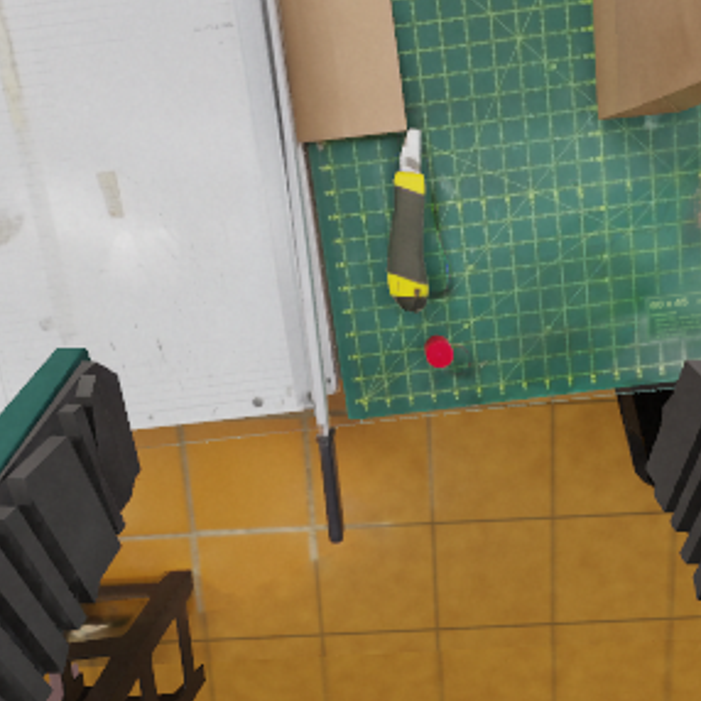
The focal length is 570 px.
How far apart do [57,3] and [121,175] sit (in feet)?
0.528

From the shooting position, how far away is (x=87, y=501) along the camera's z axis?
0.255 feet

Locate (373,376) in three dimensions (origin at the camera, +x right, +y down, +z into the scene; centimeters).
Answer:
(2.8, 2.5, 63.8)

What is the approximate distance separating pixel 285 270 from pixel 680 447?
1.701ft

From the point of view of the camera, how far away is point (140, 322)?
1.976 ft

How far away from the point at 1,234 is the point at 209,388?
0.252 metres

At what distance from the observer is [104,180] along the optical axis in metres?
0.568

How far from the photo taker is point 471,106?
1.824 ft

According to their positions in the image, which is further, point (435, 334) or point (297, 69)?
point (435, 334)

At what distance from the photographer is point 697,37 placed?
35.9cm

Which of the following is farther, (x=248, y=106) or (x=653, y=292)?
(x=653, y=292)

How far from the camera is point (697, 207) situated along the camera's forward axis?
56.1 centimetres

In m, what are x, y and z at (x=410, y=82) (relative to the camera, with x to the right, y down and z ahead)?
(0.062, -0.273, 0.555)

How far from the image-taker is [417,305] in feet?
1.942

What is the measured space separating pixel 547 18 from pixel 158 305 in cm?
48.3

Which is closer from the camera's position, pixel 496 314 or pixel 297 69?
pixel 297 69

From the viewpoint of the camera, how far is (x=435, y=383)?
0.635 metres

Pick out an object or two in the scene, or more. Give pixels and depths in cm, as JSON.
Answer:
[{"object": "white paper guillotine", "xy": [104, 106], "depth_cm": 55.0}, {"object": "green cutting mat", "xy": [694, 258], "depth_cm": 57.5}]
